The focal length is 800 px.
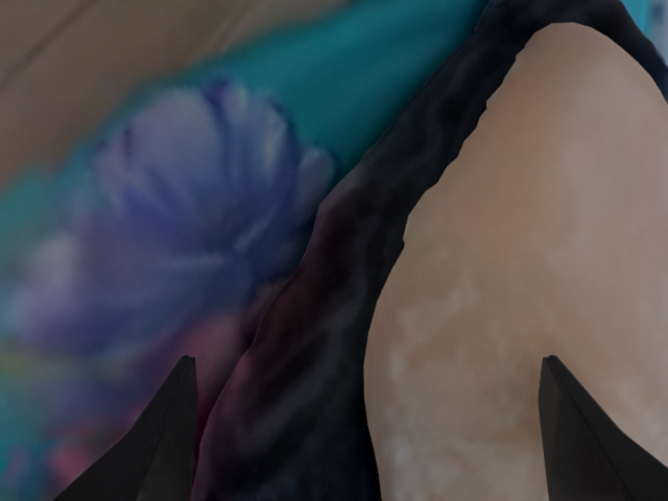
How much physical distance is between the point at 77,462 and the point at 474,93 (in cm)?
16.5

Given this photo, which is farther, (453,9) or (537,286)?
(453,9)

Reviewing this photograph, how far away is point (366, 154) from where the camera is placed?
24.7cm

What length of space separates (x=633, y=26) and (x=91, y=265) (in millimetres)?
222

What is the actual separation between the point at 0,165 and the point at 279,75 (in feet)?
0.27

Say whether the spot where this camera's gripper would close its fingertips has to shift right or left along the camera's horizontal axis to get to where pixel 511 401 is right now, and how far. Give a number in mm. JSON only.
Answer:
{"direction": "right", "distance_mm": 33}

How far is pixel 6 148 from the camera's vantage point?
189 mm

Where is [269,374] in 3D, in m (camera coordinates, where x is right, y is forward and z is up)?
(-0.016, 0.205, -0.032)

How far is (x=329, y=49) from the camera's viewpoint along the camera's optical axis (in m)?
0.24

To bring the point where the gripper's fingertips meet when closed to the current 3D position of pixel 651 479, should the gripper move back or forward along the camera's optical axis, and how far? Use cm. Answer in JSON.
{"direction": "back", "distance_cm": 4.1}

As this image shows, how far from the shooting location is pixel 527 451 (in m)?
0.18

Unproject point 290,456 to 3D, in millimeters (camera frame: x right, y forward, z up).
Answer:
(-10, 186, -48)

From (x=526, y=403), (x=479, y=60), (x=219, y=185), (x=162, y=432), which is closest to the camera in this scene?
(x=162, y=432)

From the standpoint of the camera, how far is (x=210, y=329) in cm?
21.6

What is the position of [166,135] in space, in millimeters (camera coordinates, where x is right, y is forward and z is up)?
(-44, 210, 30)

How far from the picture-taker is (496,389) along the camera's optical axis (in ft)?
0.59

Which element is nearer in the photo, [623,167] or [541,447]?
[541,447]

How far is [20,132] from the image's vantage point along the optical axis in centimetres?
19.1

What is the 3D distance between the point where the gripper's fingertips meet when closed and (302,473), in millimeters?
32

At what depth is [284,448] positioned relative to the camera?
0.19 meters

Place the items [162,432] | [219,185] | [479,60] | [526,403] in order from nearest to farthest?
[162,432], [526,403], [219,185], [479,60]

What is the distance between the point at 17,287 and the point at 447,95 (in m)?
0.15

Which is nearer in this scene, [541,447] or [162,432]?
[162,432]

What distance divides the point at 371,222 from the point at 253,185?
1.38 inches

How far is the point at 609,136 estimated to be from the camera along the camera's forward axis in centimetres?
23.7

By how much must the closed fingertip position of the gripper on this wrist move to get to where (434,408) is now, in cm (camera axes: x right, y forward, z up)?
(1.5, 0.5, -0.7)

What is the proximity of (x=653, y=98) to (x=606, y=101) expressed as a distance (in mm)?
28
